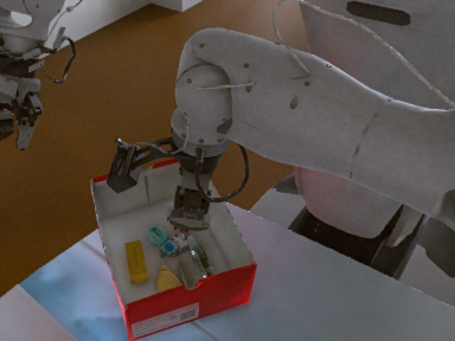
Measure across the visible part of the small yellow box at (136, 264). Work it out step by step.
Physical size ≈ 7.3 cm
Edge pixels: (133, 241), (139, 282)
Size in pixels = √((139 - 133)² + (282 - 241)²) = 41 px
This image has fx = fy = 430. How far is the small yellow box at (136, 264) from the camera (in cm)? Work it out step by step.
Depth = focal length × physical size / size in pixels = 430 × 7.3 / 41 = 76.6 cm
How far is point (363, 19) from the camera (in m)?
0.491
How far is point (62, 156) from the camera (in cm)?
211.1
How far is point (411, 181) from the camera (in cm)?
34.3
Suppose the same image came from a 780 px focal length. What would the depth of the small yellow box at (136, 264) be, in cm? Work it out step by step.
Depth = focal length × physical size / size in pixels = 780 × 7.3 / 41 = 138.9 cm
